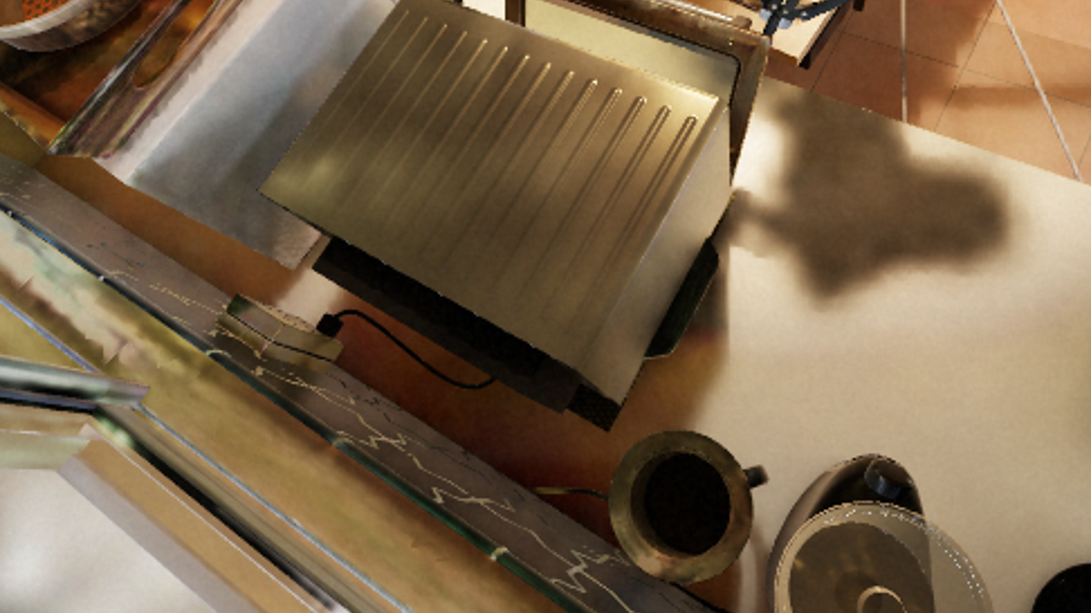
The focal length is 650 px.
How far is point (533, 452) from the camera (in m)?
0.796
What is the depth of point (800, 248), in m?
0.821
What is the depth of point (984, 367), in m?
0.731
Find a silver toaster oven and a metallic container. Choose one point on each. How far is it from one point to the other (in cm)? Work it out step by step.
Silver toaster oven: pixel (564, 138), depth ≈ 64.4 cm
Metallic container: pixel (692, 537), depth ≈ 72.2 cm
Offset across the image ≈ 45.5 cm
Depth offset = 72.2 − 64.4 = 7.8 cm
Total distance = √(offset across the image² + depth offset²) = √(45.5² + 7.8²) = 46.2 cm
